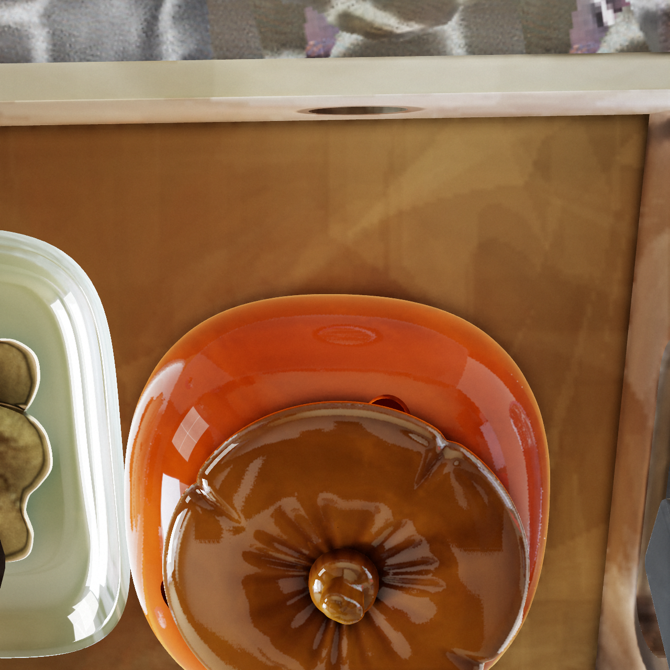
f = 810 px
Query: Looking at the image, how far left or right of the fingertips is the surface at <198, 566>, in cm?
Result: Left 2.3 cm.
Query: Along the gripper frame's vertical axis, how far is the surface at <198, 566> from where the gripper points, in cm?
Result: Down 2.2 cm.
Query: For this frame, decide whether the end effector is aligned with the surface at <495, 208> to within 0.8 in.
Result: No.
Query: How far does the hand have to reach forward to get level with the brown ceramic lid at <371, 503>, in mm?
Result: 15 mm.
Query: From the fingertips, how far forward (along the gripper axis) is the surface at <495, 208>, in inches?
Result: 3.4 in.
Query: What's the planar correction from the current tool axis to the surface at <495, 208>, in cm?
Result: Right 3.9 cm and up 1.6 cm.
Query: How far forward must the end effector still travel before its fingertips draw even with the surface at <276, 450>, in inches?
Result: 0.7 in.
